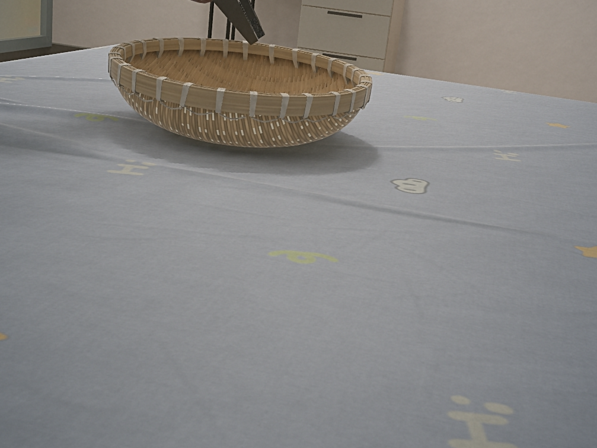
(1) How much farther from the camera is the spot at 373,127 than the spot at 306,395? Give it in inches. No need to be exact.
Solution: Roughly 25 inches.
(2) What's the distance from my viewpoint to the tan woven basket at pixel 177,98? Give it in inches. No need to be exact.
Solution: Around 30 inches.
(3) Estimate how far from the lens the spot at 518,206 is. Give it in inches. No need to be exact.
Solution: The spot at 518,206 sits about 29 inches away.
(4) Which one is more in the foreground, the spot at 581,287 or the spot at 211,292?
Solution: Should be the spot at 211,292.
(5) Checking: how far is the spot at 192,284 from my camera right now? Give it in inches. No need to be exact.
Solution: The depth is 19 inches.
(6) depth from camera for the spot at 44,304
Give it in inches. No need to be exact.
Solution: I'd say 17 inches.
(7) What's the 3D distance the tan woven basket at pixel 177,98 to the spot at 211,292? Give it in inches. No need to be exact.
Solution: approx 13 inches
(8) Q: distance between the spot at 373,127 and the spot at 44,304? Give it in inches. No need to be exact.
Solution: Looks like 26 inches.
